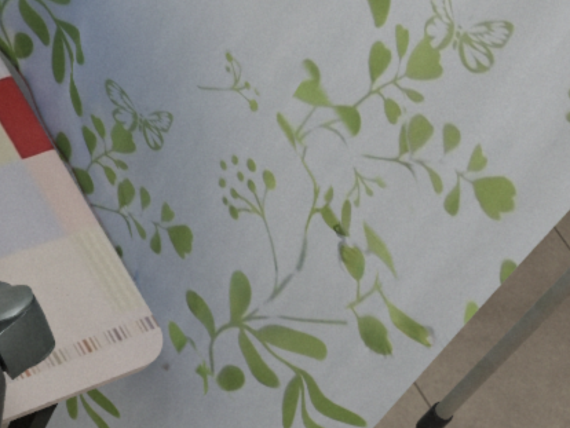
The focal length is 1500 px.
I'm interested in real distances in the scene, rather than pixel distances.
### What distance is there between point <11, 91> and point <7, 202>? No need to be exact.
0.2 m

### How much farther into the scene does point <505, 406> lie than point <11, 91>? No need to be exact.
1.0 m

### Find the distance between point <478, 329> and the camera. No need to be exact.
3.3 m

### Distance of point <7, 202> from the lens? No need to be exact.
2.1 m

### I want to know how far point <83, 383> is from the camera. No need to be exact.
2.0 m

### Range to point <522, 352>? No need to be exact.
3.3 m

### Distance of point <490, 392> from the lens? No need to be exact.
3.2 m

